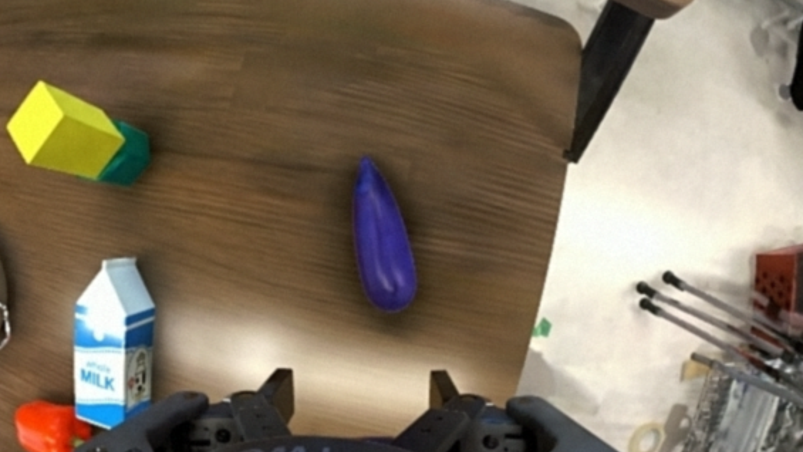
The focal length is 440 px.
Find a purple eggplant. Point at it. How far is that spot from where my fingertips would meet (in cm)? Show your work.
Where the fingertips would meet: at (360, 389), depth ≈ 19.1 cm
Purple eggplant: at (377, 256), depth ≈ 23.7 cm
Forward = object depth − fingertip depth = 23.7 − 19.1 = 4.6 cm
Right of the fingertips ≈ 0.8 cm
Down from the fingertips ≈ -5.9 cm
Total distance = √(forward² + right² + down²) = √(4.6² + 0.8² + (-5.9)²) = 7.5 cm
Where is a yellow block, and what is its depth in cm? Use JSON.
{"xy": [84, 134], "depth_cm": 18.5}
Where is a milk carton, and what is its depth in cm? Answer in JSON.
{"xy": [120, 340], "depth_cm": 22.7}
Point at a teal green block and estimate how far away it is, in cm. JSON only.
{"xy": [134, 165], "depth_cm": 24.5}
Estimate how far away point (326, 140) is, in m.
0.263
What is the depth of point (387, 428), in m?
0.269
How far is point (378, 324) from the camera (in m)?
0.267
